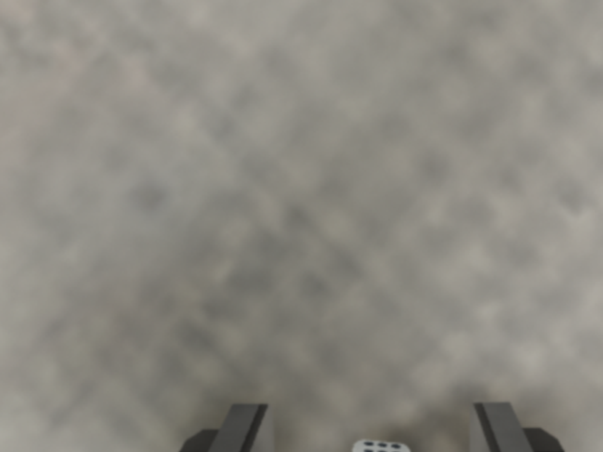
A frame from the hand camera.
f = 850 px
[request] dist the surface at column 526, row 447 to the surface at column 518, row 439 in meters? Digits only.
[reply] 0.003
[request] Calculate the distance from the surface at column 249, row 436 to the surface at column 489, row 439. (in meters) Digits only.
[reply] 0.039
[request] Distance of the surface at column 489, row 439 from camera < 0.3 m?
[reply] Yep
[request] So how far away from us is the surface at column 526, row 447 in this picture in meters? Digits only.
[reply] 0.130
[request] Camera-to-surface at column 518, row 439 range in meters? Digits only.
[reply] 0.133
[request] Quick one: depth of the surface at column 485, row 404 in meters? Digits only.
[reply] 0.148
